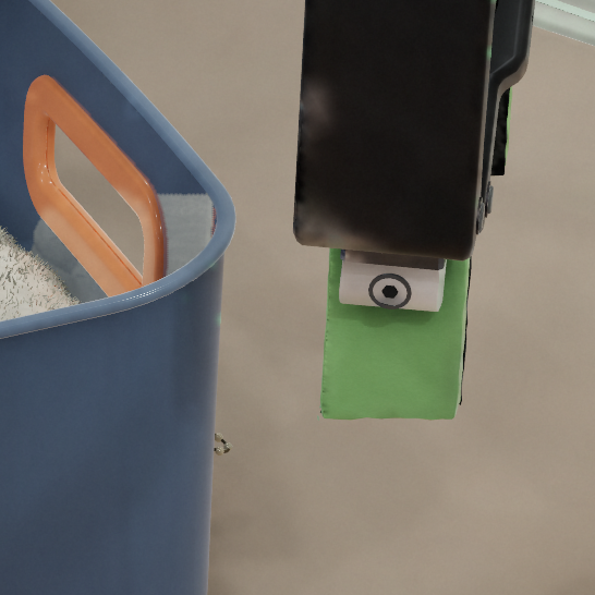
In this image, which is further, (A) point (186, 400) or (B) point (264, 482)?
(B) point (264, 482)

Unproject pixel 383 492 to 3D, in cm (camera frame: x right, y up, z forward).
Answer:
(1.9, -4.4, 76.0)

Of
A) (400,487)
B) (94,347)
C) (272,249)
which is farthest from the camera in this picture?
(272,249)

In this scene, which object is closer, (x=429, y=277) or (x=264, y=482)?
(x=429, y=277)

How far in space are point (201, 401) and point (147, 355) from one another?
0.082ft

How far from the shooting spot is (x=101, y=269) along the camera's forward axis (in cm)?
74.4

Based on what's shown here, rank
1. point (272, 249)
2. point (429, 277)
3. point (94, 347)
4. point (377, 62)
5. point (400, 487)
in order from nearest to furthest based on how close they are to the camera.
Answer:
1. point (377, 62)
2. point (429, 277)
3. point (94, 347)
4. point (400, 487)
5. point (272, 249)

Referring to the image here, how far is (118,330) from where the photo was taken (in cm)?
64.6

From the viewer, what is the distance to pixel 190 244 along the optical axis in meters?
0.696

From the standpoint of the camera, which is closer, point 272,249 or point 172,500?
point 172,500

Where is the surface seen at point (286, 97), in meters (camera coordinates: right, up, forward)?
(-0.003, 0.056, 0.943)

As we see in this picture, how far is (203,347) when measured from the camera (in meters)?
0.668

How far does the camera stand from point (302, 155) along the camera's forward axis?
503 millimetres

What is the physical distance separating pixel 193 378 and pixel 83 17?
343 mm

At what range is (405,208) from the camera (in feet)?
1.655

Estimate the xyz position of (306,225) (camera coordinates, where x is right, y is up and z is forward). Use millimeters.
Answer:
(1, 11, 508)

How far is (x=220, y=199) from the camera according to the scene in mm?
678

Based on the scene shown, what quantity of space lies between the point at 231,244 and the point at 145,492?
20.4 centimetres

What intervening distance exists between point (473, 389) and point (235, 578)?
97 mm

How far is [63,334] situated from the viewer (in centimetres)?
64.1

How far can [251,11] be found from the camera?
996mm

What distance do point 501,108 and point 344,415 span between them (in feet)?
0.296

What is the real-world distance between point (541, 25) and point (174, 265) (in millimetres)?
648
